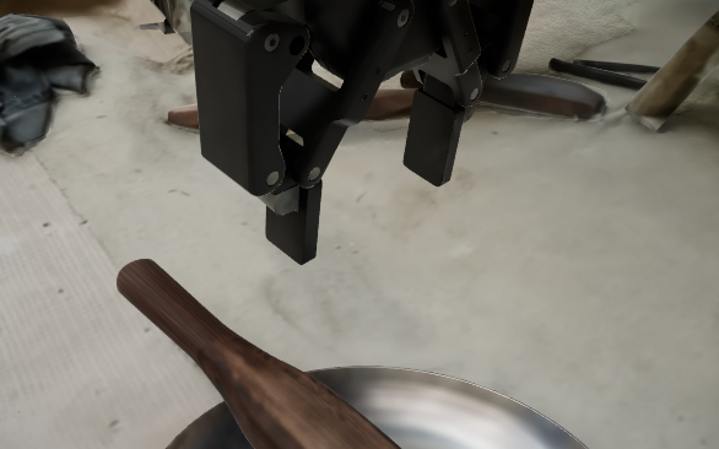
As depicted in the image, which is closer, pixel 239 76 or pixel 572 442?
pixel 239 76

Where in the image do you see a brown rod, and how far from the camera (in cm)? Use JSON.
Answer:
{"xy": [698, 58], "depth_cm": 80.5}

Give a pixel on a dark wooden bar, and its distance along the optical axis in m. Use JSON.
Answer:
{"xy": [506, 95], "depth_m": 0.881}

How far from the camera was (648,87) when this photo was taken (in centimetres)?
83.1

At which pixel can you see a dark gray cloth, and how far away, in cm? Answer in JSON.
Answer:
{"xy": [34, 47], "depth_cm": 94.6}

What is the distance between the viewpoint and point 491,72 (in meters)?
0.327

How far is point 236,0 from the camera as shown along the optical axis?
0.230 m

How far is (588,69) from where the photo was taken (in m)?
0.948

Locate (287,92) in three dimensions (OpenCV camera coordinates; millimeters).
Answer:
(-24, -43, 272)

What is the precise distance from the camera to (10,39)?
3.040 ft

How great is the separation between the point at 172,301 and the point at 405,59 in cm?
26.7

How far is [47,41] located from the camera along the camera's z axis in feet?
3.184

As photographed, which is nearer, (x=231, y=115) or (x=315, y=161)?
(x=231, y=115)

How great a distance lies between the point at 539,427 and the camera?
0.480 meters

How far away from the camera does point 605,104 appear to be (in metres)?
0.877

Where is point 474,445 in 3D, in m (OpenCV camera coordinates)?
(0.068, 0.131, 0.493)

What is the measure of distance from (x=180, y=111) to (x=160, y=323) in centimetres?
45.5

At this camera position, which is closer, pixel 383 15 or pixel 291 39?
pixel 291 39

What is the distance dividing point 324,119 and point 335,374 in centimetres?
27.4

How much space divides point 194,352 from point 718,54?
598mm
